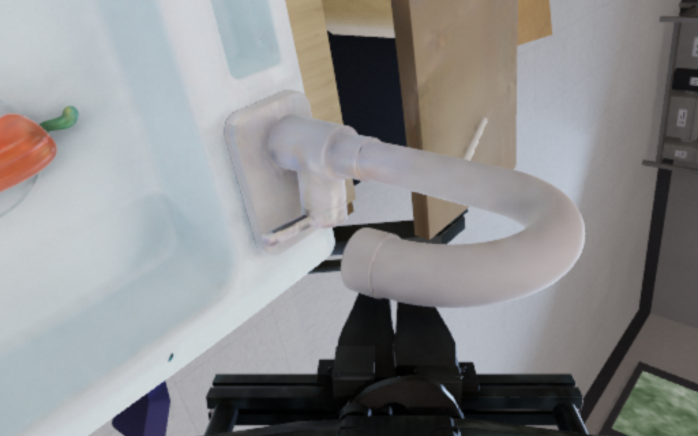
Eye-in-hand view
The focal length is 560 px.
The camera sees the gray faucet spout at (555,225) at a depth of 6.7 in.
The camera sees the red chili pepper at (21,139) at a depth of 9.7 in.
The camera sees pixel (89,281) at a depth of 12.3 in.
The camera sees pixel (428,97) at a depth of 16.1 in.
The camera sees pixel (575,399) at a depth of 5.7 in.
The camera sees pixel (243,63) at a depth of 12.1 in.
